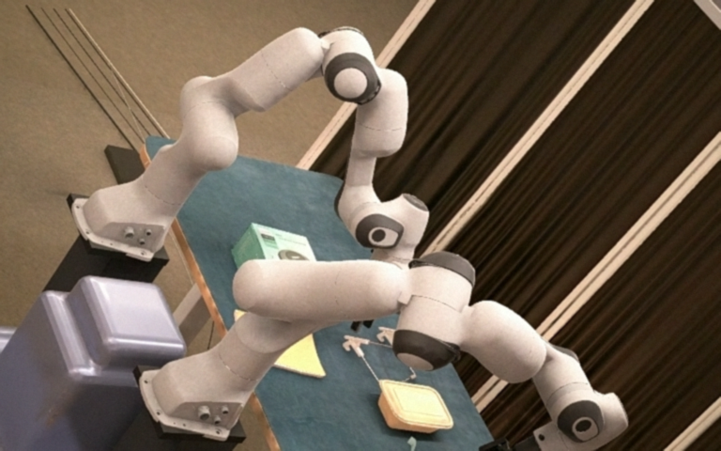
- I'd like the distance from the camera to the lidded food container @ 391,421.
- ~10.2 ft
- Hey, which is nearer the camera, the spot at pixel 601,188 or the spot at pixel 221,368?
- The spot at pixel 221,368
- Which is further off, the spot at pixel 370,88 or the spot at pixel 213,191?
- The spot at pixel 213,191
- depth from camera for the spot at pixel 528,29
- ~12.6 ft
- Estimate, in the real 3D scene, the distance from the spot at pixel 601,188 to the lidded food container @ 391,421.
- ~3.0 ft
